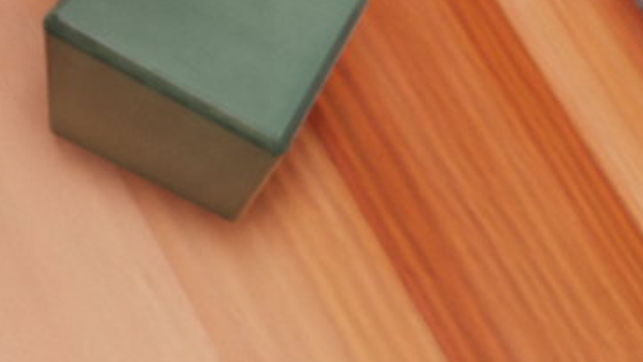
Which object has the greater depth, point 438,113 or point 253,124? point 438,113
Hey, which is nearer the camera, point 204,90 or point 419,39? point 204,90
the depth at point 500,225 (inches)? 4.6
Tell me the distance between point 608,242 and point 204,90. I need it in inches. 3.7
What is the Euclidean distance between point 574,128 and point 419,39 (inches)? 1.6
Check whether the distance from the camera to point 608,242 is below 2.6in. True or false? False
